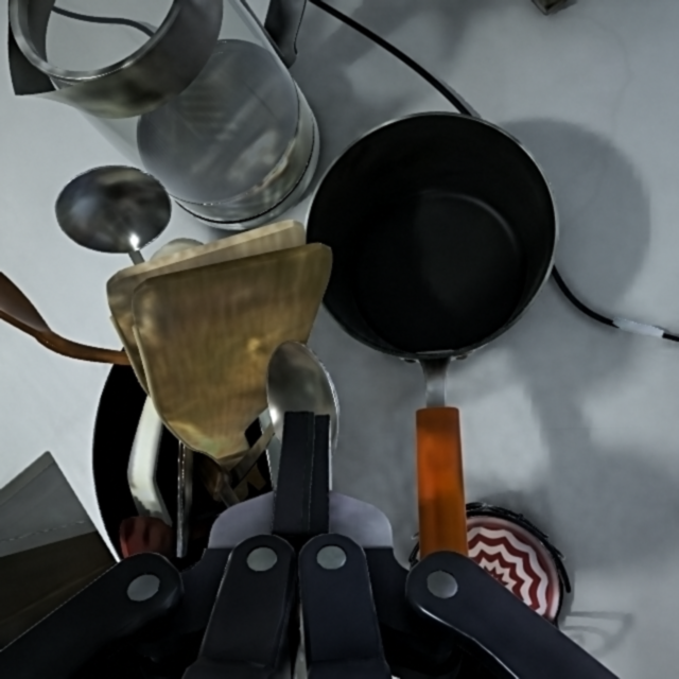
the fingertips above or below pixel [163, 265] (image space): below
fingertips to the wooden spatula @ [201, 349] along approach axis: 145 millimeters
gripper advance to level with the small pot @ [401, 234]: 393 millimeters
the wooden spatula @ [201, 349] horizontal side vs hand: left
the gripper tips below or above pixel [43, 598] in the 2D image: above
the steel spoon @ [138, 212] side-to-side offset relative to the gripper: left by 116 millimeters
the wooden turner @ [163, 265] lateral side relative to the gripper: left
